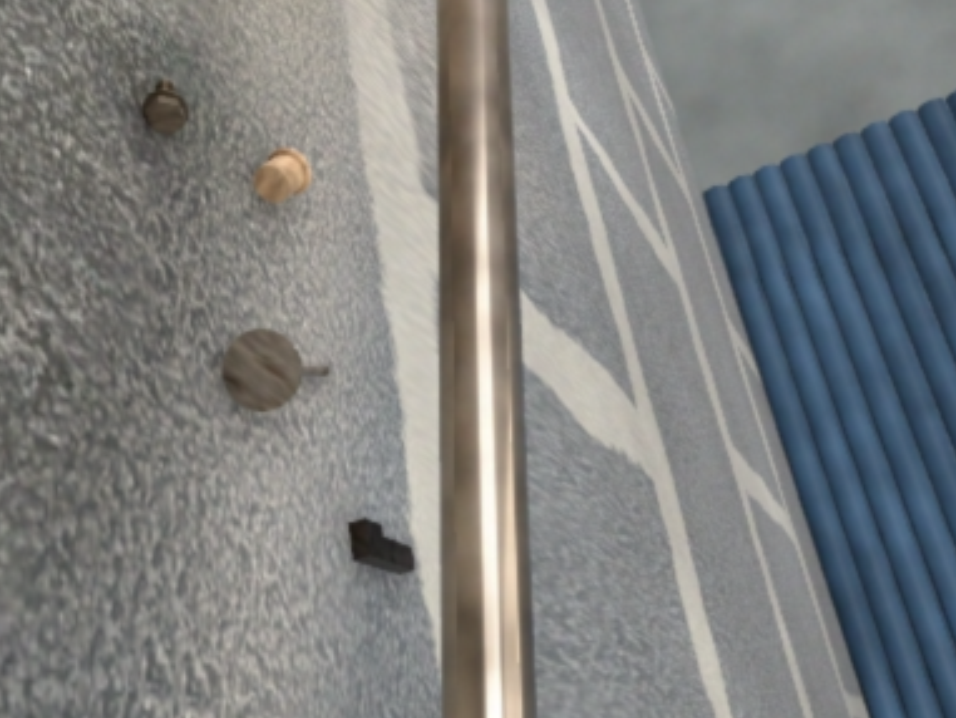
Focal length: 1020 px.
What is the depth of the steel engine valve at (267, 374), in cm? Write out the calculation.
True size ≈ 3.3 cm
Endpoints: (245, 406), (292, 341)
Size in pixels = √((292 - 245)² + (406 - 341)²) = 80 px
Depth = focal length · true size / size in pixels = 1020 · 3.3 / 80 = 42.1 cm
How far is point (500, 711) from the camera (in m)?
0.089
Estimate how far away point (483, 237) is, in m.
0.107
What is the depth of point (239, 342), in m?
0.418
